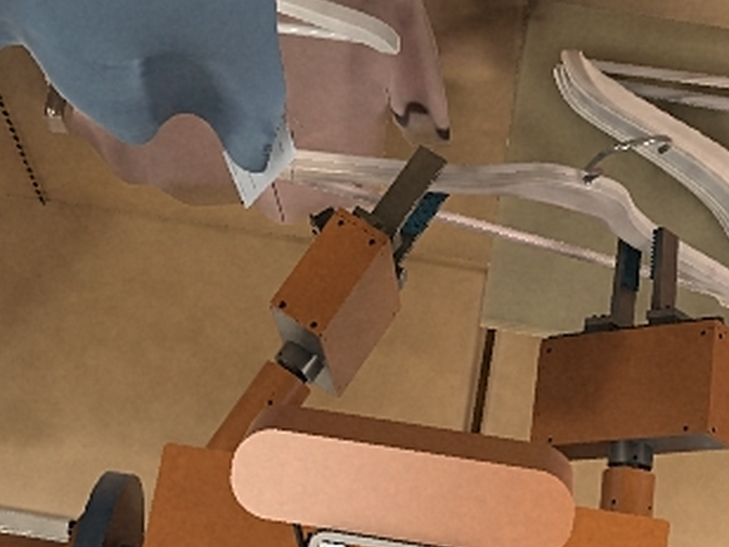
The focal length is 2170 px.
- Which is farther out, the hanger at (x=604, y=197) or pixel (x=173, y=202)?
- pixel (x=173, y=202)
- Need to know the nearer one: pixel (x=358, y=477) or pixel (x=157, y=145).
- pixel (x=358, y=477)
- How far is pixel (x=188, y=166) from me, looking through this camera? Roughly is fine. Don't use digits.
- two hundred twenty-eight centimetres
- In terms of distance to the camera, which is greater: pixel (x=228, y=387) or pixel (x=671, y=268)?
- pixel (x=228, y=387)
- Estimate how far from the lens pixel (x=573, y=346) is. Roughly is fine. Don't use digits.
- one hundred sixty-seven centimetres
- Can you measure the hanger at (x=604, y=197) to pixel (x=157, y=145)? Roughly is fine. Don't use digits.
- seventy-six centimetres
